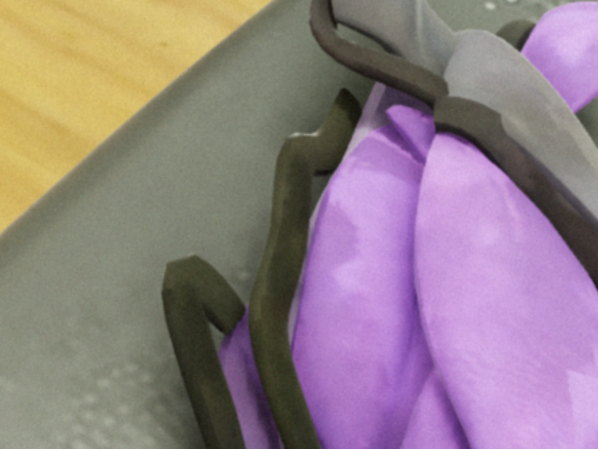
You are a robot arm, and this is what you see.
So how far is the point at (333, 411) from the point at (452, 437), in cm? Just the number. 1.8
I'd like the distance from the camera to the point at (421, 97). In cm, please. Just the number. 18.0
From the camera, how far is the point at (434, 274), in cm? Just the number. 15.5
